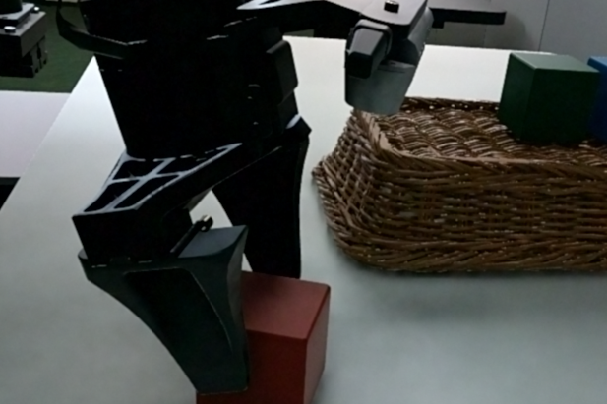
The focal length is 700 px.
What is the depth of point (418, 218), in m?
0.44
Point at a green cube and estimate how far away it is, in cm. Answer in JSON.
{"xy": [544, 86], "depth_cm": 46.8}
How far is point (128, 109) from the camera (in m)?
0.25
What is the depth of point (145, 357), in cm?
34.6
